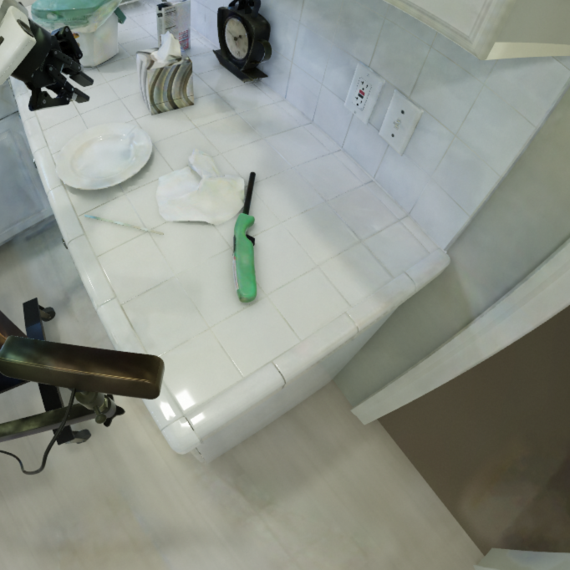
From where the picture was taken, the striped tissue box at 165,82 is about seventy-eight centimetres away.
In this photo, of the white plate at 116,154 and the green handled gas lighter at 241,255, the one closer to the camera is the green handled gas lighter.
The real-world distance between the white plate at 116,154 and the green handled gas lighter at 241,255 is approximately thirty-eight centimetres.
The image puts pixel 251,51 at a depth of eighty-six centimetres.
Going straight from pixel 428,542 to pixel 111,464 covers one hundred twenty-eight centimetres.
The camera sees the crumpled napkin at 202,190 at a depth of sixty-nine centimetres.
Comparing pixel 496,160 and pixel 362,515, the smaller distance from the camera belongs to pixel 496,160.
Of pixel 111,464 and pixel 493,94, the camera is farther from pixel 111,464.
